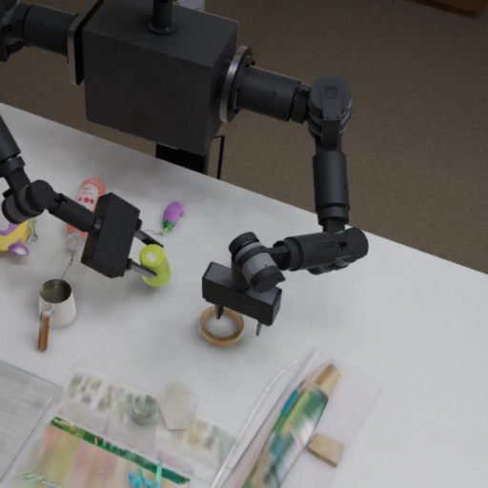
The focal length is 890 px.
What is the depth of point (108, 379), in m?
1.86
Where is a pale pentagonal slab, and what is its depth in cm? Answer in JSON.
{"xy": [169, 399], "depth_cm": 183.5}
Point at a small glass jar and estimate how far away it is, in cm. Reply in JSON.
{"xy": [146, 416], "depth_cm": 177.1}
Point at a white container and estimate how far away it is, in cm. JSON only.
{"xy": [56, 307], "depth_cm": 188.2}
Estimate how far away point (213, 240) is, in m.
2.14
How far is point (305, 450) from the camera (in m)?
1.80
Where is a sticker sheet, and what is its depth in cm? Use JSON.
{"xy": [88, 405], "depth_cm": 181.4}
